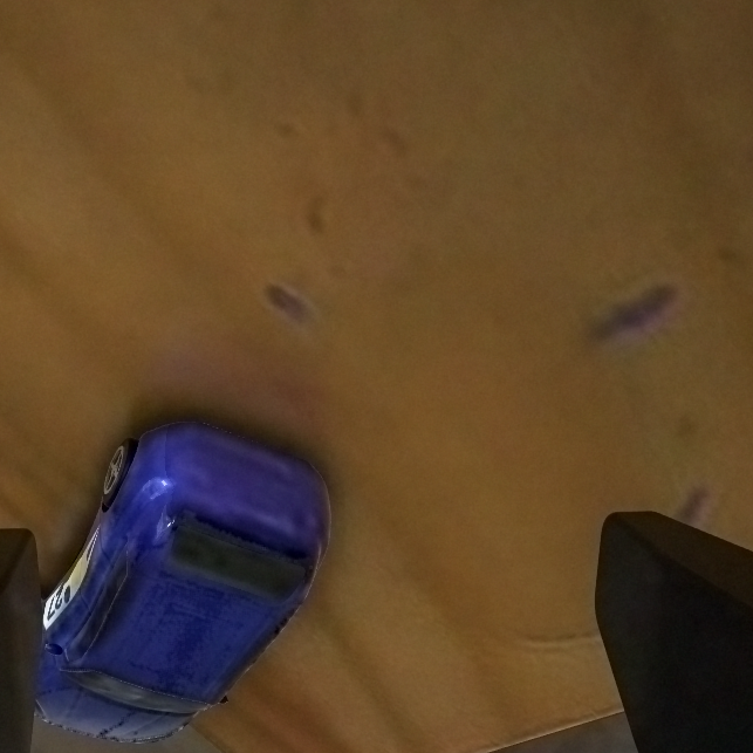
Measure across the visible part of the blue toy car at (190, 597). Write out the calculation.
Real size ≈ 3.3 cm
Edge pixels: (81, 544), (274, 639)
Apparent size = sqrt((274 - 81)^2 + (639 - 544)^2) = 215 px
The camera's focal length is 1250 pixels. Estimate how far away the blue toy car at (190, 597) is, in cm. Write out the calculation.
Depth = focal length * real size / apparent size = 1250 * 3.3 / 215 = 19.2 cm
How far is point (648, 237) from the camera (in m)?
0.158
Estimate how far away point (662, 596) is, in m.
0.094
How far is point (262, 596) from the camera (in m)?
0.174
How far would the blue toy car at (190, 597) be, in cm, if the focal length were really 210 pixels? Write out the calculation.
Depth = focal length * real size / apparent size = 210 * 3.3 / 215 = 3.2 cm
